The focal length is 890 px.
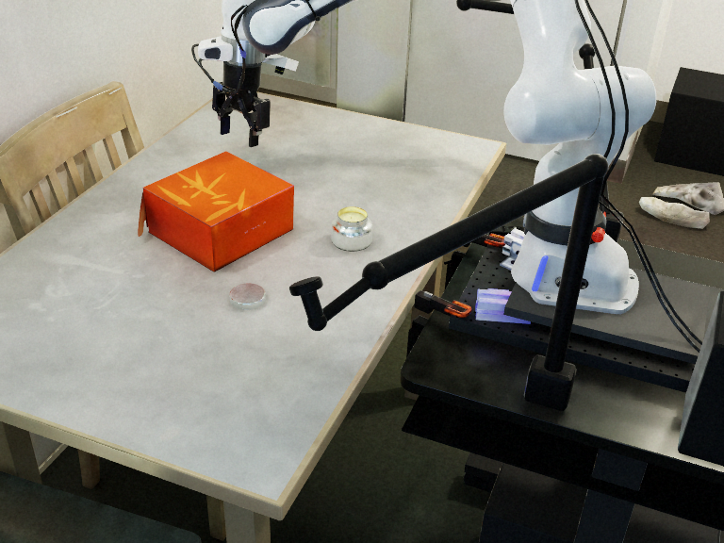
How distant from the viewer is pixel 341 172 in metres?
1.989

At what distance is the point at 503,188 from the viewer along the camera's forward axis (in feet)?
11.440

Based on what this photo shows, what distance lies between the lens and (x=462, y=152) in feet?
6.848

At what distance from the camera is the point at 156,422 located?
1335mm

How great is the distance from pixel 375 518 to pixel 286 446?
3.007ft

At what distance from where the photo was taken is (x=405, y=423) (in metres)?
1.609

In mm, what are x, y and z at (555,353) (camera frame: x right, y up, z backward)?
(298, -127, -1368)

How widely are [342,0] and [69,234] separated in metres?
0.698

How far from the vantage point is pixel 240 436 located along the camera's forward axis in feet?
4.320

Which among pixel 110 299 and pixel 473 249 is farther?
pixel 473 249

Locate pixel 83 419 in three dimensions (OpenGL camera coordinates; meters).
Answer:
(-0.418, -0.223, -1.334)

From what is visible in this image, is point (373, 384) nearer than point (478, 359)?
No

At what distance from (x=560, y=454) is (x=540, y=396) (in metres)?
0.202

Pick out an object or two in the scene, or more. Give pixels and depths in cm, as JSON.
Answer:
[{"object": "orange box", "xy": [189, 212], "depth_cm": 163.4}, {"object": "round lid", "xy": [242, 295], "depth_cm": 157.8}, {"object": "wooden chair", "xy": [41, 154], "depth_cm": 183.0}, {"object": "silver jar", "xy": [355, 238], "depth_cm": 171.2}, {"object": "shoe", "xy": [666, 214], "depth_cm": 328.7}]

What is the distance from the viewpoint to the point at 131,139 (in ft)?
6.740

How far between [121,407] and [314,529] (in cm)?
89.2

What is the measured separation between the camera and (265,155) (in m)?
2.043

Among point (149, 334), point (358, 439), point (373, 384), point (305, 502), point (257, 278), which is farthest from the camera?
point (373, 384)
